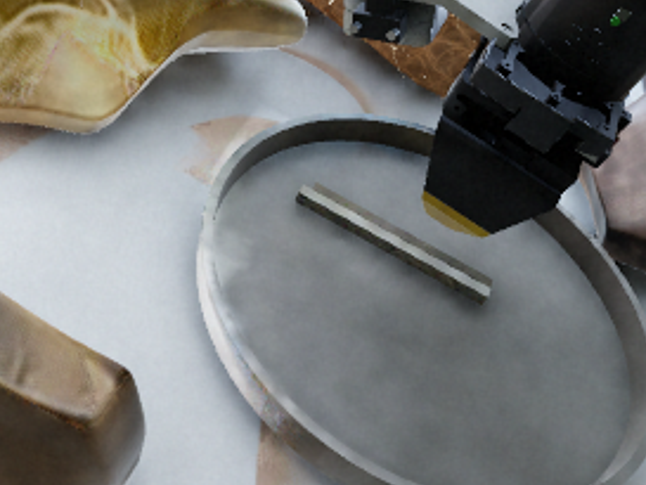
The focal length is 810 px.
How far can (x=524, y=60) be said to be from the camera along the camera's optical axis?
33.6 cm

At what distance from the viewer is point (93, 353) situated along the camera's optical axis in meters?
0.248

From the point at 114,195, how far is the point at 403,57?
235mm

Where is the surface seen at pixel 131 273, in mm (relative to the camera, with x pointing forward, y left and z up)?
(375, 90, -14)

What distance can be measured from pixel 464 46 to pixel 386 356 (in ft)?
0.786

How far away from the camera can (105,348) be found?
1.129ft

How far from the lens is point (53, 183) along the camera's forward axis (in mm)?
393

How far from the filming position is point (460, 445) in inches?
14.51

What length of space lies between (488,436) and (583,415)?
0.059m

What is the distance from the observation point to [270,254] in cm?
40.2

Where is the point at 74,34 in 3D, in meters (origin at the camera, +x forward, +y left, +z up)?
(0.397, 0.126, 0.106)

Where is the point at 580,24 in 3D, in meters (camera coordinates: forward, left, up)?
(0.316, -0.098, 0.084)

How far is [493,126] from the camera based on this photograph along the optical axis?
0.350 metres

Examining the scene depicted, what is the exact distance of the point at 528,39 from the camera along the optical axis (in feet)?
1.093

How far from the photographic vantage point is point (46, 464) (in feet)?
0.819
